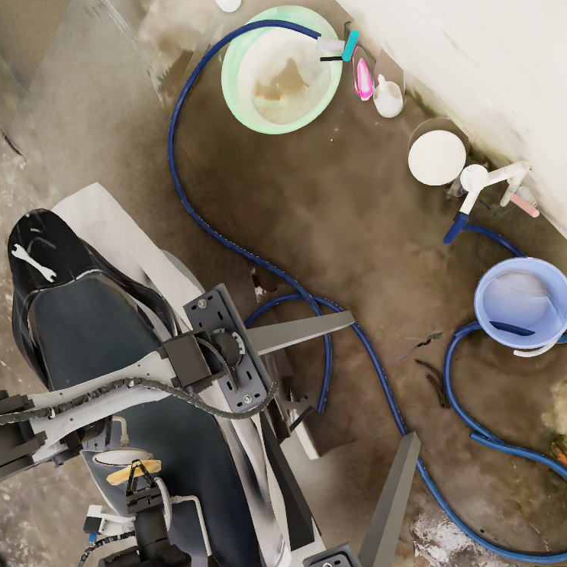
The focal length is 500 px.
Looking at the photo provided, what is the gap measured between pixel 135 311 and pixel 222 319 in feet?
1.293

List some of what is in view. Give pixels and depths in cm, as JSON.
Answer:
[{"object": "blue water hose", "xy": [211, 231], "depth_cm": 196.0}, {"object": "round white container", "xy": [430, 166], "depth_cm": 166.8}, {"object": "blue bucket", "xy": [513, 301], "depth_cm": 162.2}, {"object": "round side mirror", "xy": [124, 455], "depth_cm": 101.8}]

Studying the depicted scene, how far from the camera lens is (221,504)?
3.711ft

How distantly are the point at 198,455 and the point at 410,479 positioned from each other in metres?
0.579

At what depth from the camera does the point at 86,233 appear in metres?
1.341

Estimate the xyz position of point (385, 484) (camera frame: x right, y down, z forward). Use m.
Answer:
(0.259, 0.510, 1.277)

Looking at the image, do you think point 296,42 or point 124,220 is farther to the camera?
point 296,42

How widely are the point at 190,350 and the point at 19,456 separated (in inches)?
10.04

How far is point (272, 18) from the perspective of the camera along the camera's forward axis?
177.5 centimetres

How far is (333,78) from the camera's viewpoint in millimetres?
1683

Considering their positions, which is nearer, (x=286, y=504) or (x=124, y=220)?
(x=124, y=220)

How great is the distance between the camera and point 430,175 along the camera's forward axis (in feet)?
5.472

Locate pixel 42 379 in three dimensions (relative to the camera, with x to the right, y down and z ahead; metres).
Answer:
(-0.586, 0.234, 1.227)

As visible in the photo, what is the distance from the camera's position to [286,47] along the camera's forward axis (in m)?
1.861

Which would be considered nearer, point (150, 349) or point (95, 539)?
point (95, 539)

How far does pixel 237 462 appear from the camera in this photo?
128.3cm

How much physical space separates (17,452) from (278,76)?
1653mm

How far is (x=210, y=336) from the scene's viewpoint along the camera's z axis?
778 millimetres
